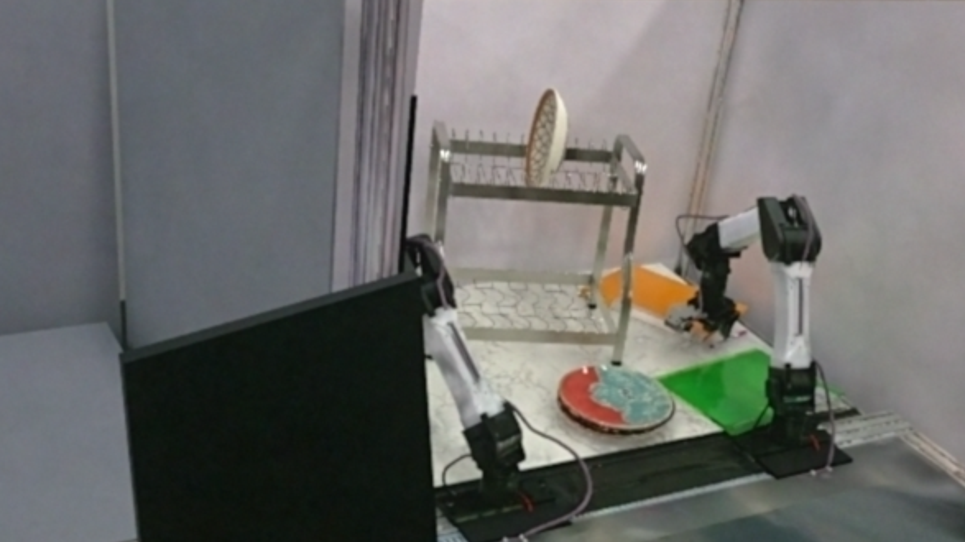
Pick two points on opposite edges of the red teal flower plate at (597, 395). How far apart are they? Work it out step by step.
Real size ≈ 21.7 cm
Opposite edges: (560, 396), (670, 396)
Size in the image = 670 − 560 = 110 px
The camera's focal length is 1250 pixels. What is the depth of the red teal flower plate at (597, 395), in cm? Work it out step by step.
Depth = focal length × real size ÷ size in the image = 1250 × 21.7 ÷ 110 = 246.6 cm
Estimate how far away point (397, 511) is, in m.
1.220
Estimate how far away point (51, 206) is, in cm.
231.7
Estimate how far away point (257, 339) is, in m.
1.086
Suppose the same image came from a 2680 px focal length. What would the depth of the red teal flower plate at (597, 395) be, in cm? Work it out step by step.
Depth = focal length × real size ÷ size in the image = 2680 × 21.7 ÷ 110 = 528.7 cm
